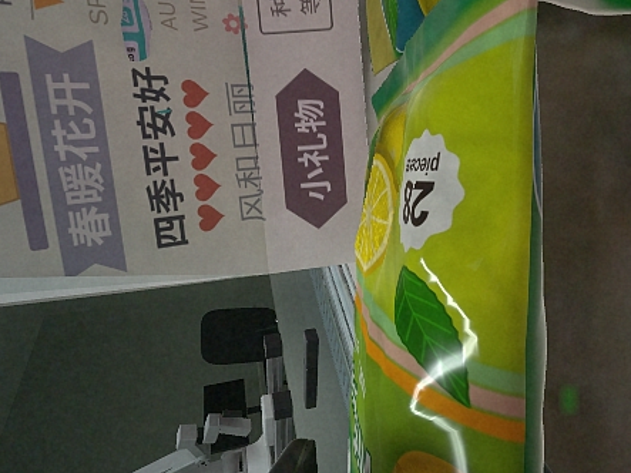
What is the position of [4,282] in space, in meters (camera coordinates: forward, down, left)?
(0.207, 0.019, 0.135)

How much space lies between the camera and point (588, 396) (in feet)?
0.305

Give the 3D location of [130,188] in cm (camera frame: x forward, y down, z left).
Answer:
(21.0, -2.3, 8.5)

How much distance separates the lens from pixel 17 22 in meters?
0.185

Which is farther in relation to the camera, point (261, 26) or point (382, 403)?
point (261, 26)

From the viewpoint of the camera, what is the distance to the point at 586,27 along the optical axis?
8.1cm

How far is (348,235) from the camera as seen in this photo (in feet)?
0.780

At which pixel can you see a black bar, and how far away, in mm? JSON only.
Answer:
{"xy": [312, 344], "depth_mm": 421}

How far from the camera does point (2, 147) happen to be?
0.620 feet

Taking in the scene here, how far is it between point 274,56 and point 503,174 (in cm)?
19.0

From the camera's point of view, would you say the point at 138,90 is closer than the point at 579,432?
No

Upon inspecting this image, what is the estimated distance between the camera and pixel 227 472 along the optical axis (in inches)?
38.61

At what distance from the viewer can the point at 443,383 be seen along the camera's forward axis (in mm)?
69

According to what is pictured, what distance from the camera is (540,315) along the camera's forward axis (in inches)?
2.42

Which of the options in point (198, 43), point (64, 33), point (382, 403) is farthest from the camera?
point (198, 43)

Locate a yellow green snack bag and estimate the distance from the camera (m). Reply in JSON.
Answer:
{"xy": [413, 386], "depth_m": 0.075}

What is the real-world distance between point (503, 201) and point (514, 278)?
1.1cm

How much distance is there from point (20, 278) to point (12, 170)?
0.158ft

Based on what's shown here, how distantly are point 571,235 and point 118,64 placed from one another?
200mm
